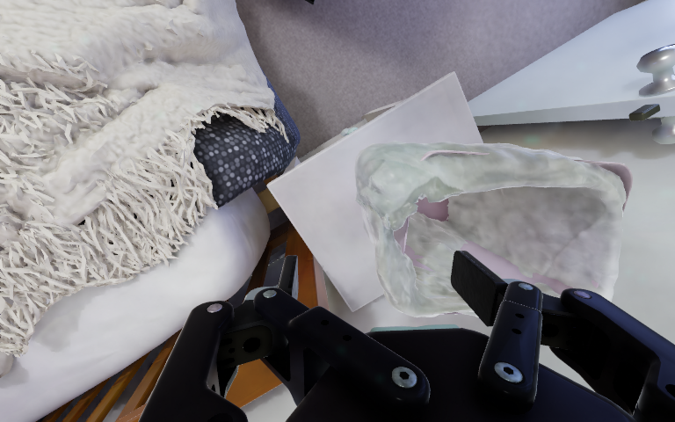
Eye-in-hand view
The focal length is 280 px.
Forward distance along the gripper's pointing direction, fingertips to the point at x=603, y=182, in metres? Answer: 0.098 metres
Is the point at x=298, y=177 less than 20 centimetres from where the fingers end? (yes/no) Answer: no
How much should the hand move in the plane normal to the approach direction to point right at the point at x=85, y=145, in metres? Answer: left by 0.332 metres, up by 0.054 metres
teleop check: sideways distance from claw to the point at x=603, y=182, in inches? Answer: right by 9.6 inches
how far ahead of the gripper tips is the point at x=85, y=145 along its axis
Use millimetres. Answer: 250 millimetres
